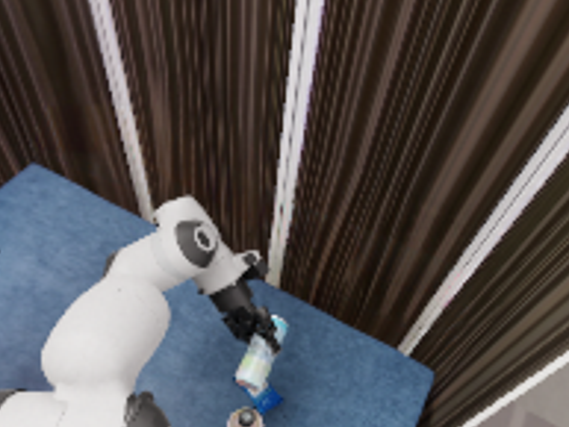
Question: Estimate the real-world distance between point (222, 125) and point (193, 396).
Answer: 66cm

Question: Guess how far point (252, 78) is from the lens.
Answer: 120cm

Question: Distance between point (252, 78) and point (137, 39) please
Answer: 32cm

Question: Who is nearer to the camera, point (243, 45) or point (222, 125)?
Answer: Point (243, 45)

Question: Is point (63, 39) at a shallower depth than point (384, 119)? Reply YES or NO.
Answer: NO

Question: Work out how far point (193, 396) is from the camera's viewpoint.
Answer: 120cm

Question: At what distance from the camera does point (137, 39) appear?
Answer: 136cm

